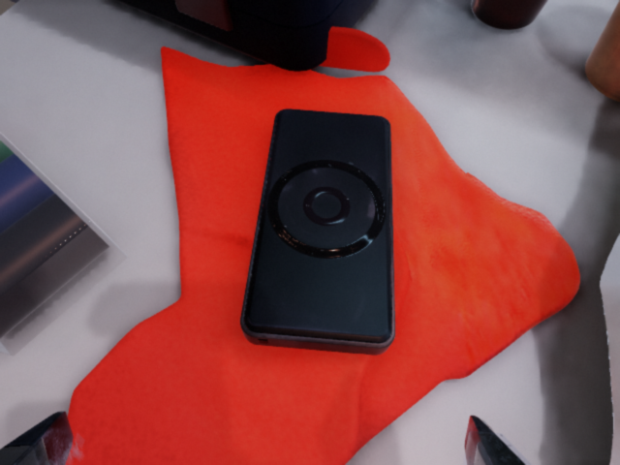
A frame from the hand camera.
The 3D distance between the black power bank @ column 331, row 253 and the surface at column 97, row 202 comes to 14.9 centimeters.
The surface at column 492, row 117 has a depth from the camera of 27.6 centimeters.
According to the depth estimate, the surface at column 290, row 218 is 21.4 centimeters from the camera.
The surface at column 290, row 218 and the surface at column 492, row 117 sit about 15.9 centimeters from each other.
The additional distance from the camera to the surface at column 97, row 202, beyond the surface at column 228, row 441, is 6.7 centimeters.
